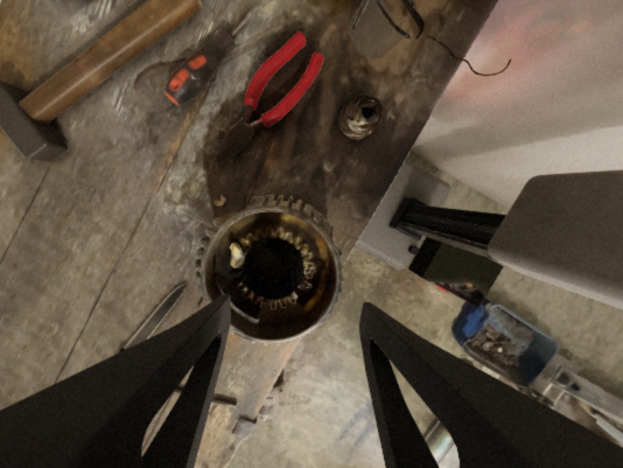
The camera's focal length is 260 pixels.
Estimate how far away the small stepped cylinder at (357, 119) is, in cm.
31.5
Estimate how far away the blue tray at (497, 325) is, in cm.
137.7
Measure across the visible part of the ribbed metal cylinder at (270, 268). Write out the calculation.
Physical size ~ 13.2 cm
Edges: (239, 211), (306, 334)
Size in the image = sqrt((306 - 239)**2 + (334 - 211)**2) = 140 px
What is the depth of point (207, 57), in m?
0.32
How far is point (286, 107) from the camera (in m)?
0.33
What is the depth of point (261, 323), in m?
0.27
